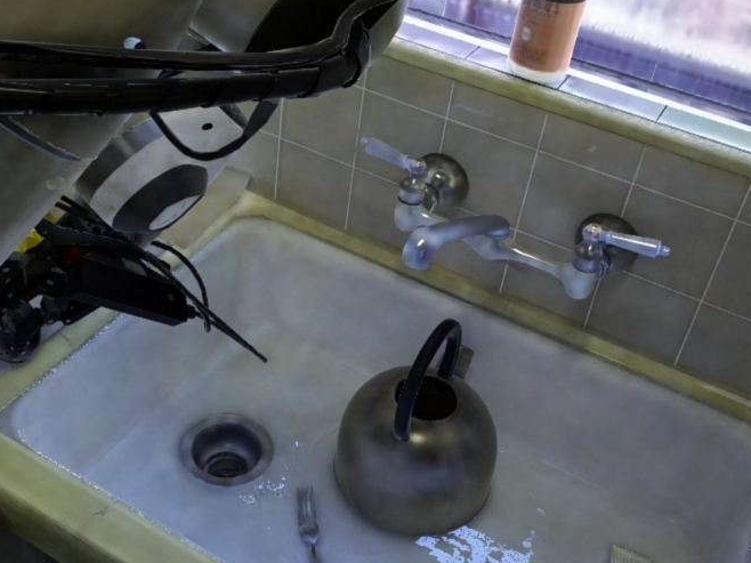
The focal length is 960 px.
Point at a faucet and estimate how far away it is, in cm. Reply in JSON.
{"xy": [583, 284], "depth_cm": 99.3}
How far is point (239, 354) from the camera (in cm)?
130.7
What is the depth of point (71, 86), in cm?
34.8
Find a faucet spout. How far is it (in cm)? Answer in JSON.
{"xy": [422, 242], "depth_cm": 91.2}
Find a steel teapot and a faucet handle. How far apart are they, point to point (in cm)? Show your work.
Steel teapot: pixel (442, 435), depth ~ 105.7 cm
Faucet handle: pixel (590, 232), depth ~ 96.8 cm
Gap across the image ~ 26.4 cm
Depth gap = 105.7 - 96.8 = 8.9 cm
Straight-line distance = sqrt(gap across the image**2 + depth gap**2) = sqrt(26.4**2 + 8.9**2) = 27.9 cm
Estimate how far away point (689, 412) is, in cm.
109.3
